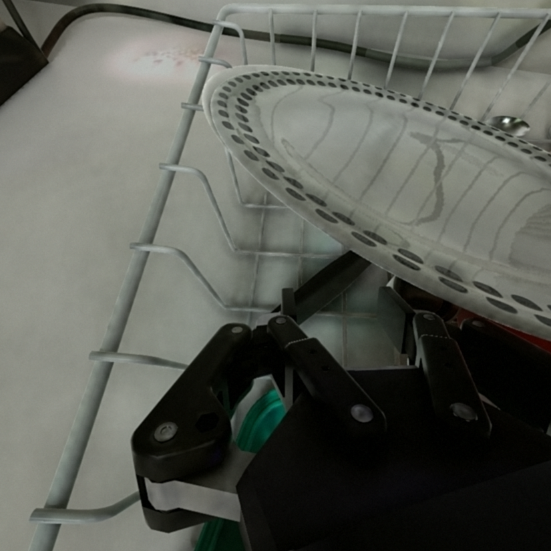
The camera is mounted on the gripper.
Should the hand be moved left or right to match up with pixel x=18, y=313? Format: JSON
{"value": "left"}
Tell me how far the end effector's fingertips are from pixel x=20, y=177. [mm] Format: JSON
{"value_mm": 317}
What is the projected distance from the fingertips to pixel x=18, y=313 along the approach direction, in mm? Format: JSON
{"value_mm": 39}
